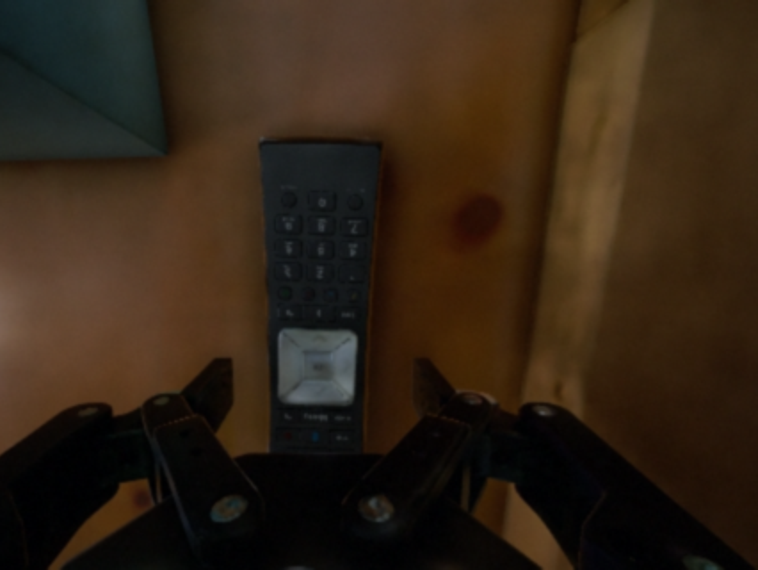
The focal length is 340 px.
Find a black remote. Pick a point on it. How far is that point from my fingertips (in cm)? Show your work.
Where the fingertips would meet: pixel (323, 371), depth ≈ 16.1 cm
Black remote: pixel (342, 191), depth ≈ 13.6 cm
Ahead = object depth - fingertip depth = 13.6 - 16.1 = -2.5 cm
Right of the fingertips ≈ 0.9 cm
Down from the fingertips ≈ -7.7 cm
Distance = √(ahead² + right² + down²) = √((-2.5)² + 0.9² + (-7.7)²) = 8.1 cm
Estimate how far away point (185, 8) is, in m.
0.150
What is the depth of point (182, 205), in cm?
16.5
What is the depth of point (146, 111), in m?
0.144
